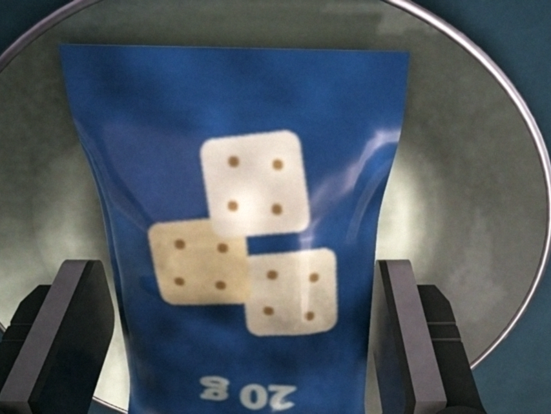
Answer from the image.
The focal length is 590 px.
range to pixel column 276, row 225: 10.4 cm
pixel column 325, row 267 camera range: 10.7 cm
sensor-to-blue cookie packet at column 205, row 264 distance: 10.9 cm
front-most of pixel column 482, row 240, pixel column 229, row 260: Pixel column 229, row 260
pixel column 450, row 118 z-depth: 12.1 cm
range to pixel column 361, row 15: 10.5 cm
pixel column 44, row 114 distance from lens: 12.1 cm
